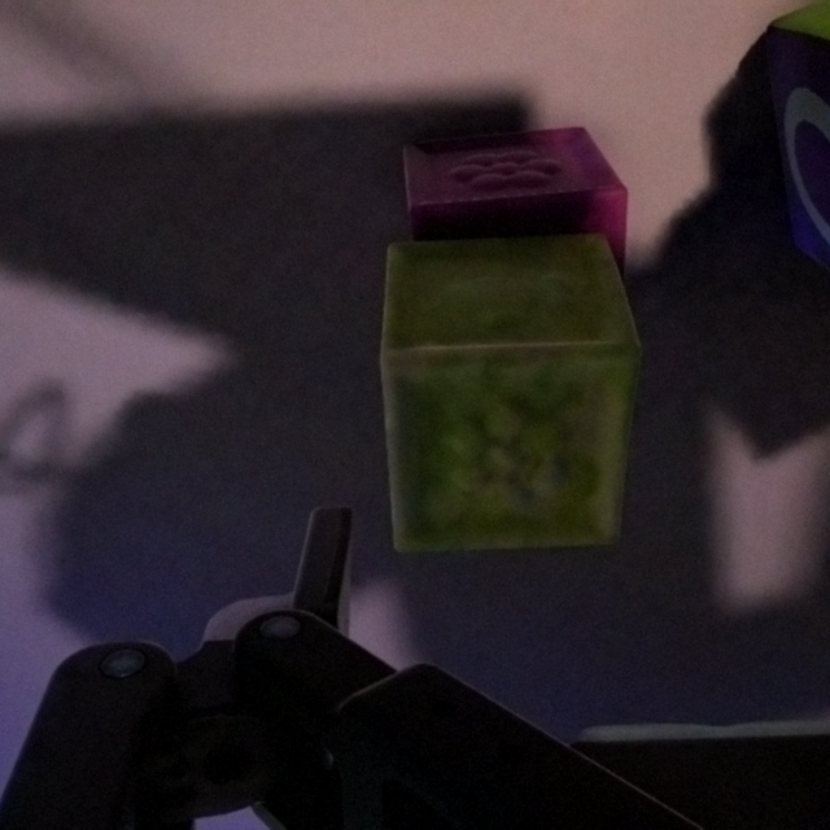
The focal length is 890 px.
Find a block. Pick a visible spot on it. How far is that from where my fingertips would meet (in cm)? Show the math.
Where the fingertips would meet: at (580, 514), depth ≈ 16.9 cm
Block: at (496, 368), depth ≈ 18.2 cm
Ahead = object depth - fingertip depth = 18.2 - 16.9 = 1.3 cm
Right of the fingertips ≈ -1.5 cm
Down from the fingertips ≈ -2.8 cm
Straight-line distance = √(ahead² + right² + down²) = √(1.3² + (-1.5)² + (-2.8)²) = 3.4 cm
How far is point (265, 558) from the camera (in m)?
0.355
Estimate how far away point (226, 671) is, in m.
0.113
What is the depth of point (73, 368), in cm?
30.6
